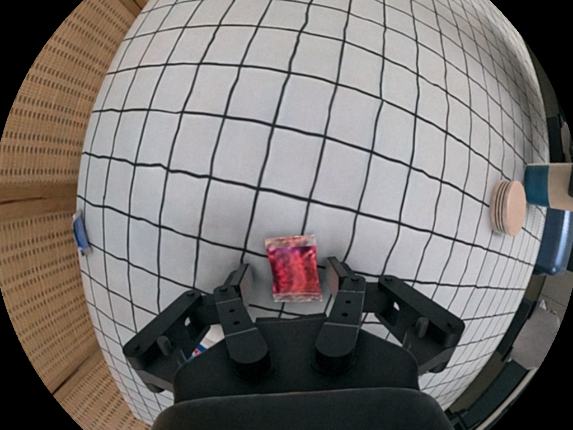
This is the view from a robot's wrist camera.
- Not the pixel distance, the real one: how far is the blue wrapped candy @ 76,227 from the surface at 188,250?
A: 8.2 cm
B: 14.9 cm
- B
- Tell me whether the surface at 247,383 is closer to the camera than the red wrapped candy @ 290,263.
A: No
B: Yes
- B
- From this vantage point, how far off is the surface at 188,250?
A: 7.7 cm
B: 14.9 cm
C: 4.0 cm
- B
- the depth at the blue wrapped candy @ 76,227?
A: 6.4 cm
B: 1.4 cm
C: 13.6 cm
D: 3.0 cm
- C
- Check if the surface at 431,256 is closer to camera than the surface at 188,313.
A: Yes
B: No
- B
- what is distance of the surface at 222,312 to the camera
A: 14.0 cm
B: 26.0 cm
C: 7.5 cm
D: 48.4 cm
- C
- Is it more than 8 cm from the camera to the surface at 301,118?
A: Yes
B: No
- A
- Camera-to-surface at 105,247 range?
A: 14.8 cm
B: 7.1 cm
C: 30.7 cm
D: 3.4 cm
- A
